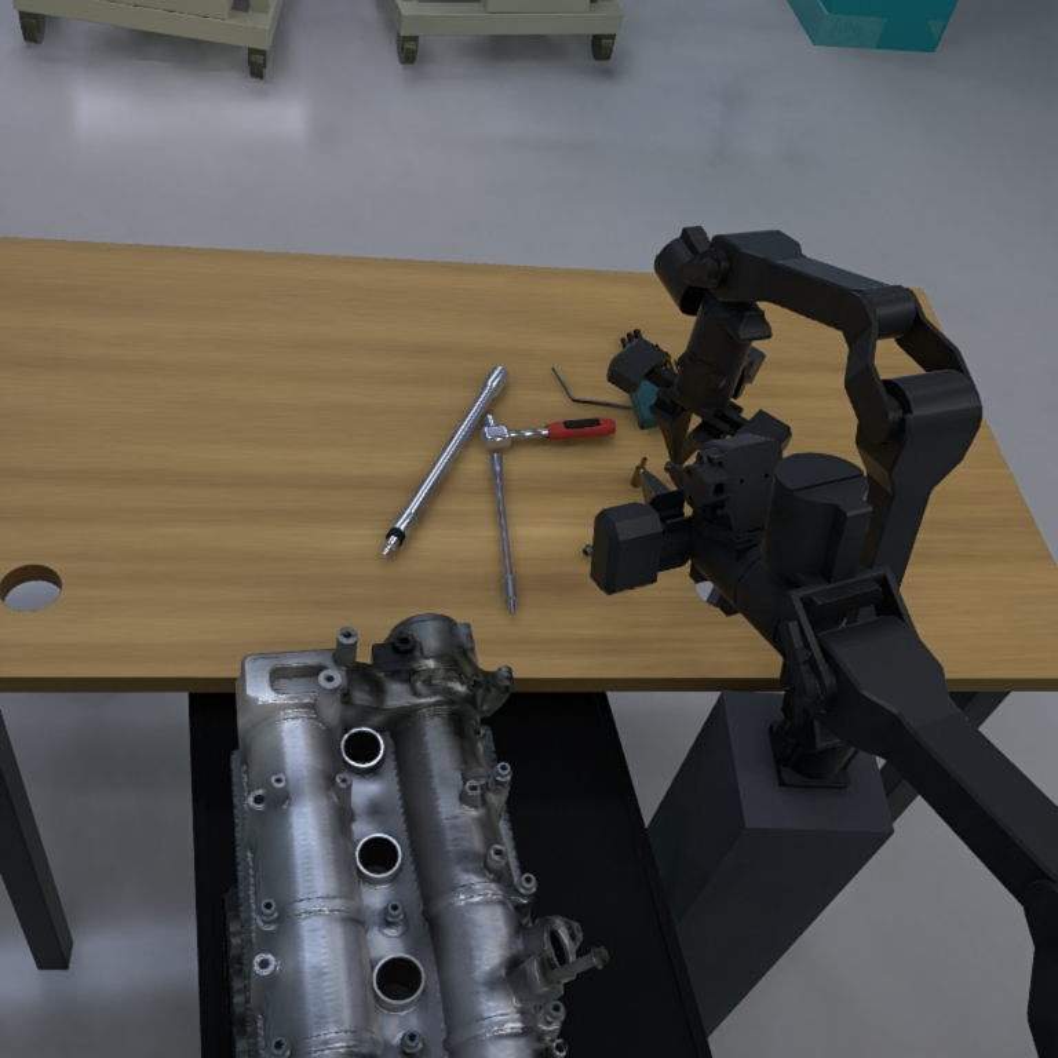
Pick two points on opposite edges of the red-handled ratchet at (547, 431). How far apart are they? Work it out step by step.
Physical span ≈ 15.0 cm
Opposite edges: (481, 431), (615, 431)
Span in the image = 615 − 481 = 134 px
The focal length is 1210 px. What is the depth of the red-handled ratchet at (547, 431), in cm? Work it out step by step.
Distance from the camera = focal length × physical span ÷ span in the image = 1210 × 15.0 ÷ 134 = 135.4 cm
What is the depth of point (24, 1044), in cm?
154.7
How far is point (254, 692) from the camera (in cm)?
81.1
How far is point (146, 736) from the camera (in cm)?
184.5
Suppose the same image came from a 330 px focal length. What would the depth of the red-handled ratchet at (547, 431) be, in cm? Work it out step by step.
Distance from the camera = focal length × physical span ÷ span in the image = 330 × 15.0 ÷ 134 = 36.9 cm
